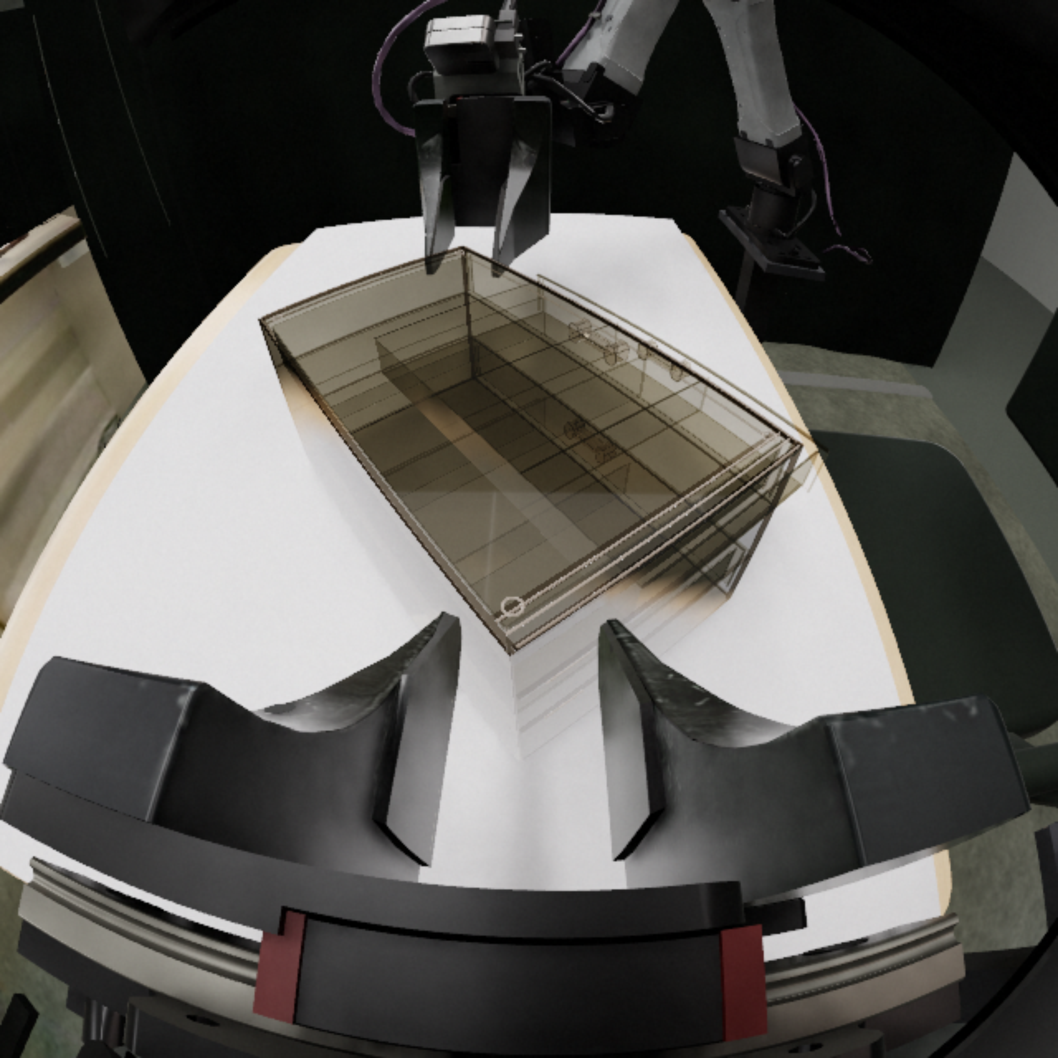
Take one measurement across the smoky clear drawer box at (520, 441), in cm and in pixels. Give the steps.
True size ~ 15.9 cm
Edge pixels: (370, 555), (659, 338)
Size in the image = sqrt((659 - 370)**2 + (555 - 338)**2) = 361 px
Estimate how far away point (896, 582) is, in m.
0.532
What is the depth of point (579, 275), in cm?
50.3
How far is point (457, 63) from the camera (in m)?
0.246
